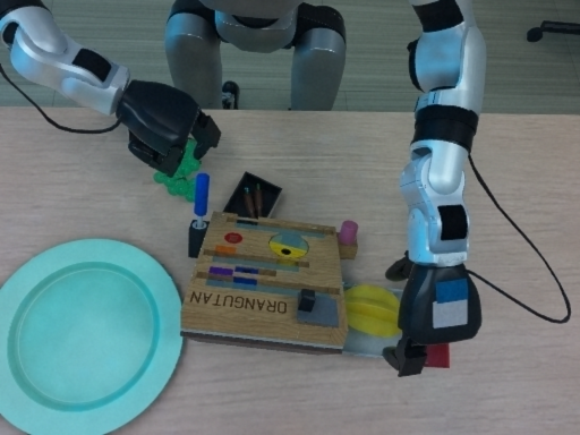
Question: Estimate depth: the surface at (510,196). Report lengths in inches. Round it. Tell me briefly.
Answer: 27 inches.

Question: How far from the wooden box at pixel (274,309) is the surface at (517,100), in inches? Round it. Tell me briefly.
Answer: About 61 inches apart.

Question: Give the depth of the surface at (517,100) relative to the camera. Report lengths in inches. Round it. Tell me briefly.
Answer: 62 inches, roughly.

